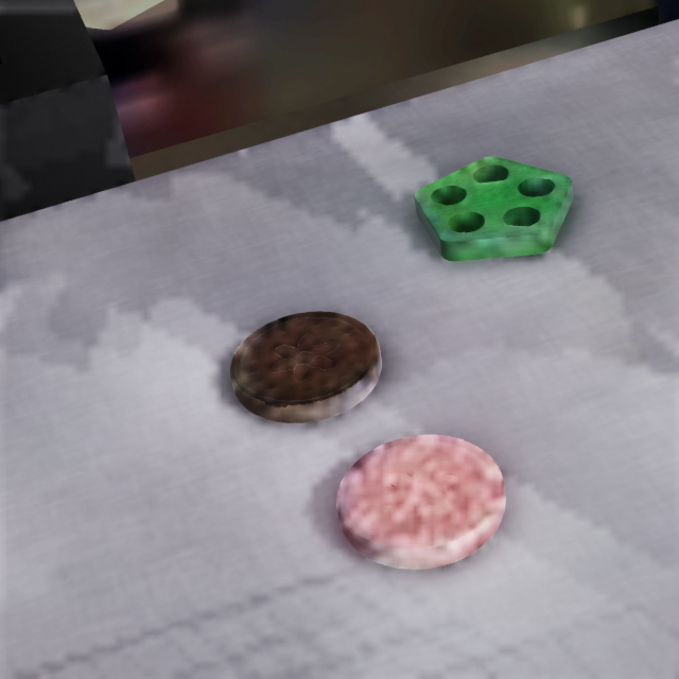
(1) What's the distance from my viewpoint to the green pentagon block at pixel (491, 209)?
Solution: 19.9 inches.
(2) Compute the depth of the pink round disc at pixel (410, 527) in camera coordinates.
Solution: 15.6 inches.
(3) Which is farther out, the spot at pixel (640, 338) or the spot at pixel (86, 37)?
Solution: The spot at pixel (86, 37).
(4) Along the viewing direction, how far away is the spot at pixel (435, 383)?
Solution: 17.8 inches.
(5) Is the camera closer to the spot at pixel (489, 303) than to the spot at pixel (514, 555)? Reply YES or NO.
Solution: NO.
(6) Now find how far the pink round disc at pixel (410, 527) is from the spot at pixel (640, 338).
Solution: 4.2 inches.
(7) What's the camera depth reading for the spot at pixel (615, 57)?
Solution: 23.3 inches.
